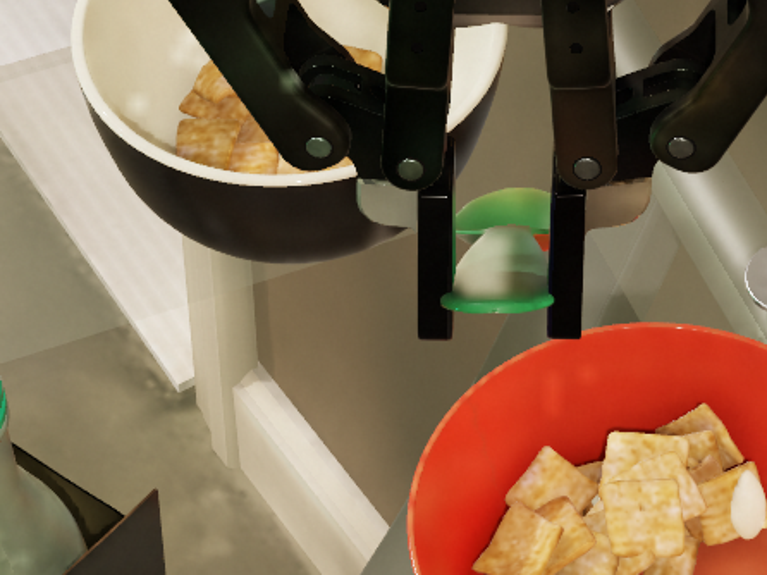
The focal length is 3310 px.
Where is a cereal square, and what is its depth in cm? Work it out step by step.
Pixel: (659, 512)
Edges: (653, 433), (653, 553)
Apparent size = 553 - 433 = 120 px
Real size ≈ 3.0 cm
Depth = focal length · real size / apparent size = 3310 · 3.0 / 120 = 82.8 cm
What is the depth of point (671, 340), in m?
0.824
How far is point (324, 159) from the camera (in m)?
0.632
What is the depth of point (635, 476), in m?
0.816
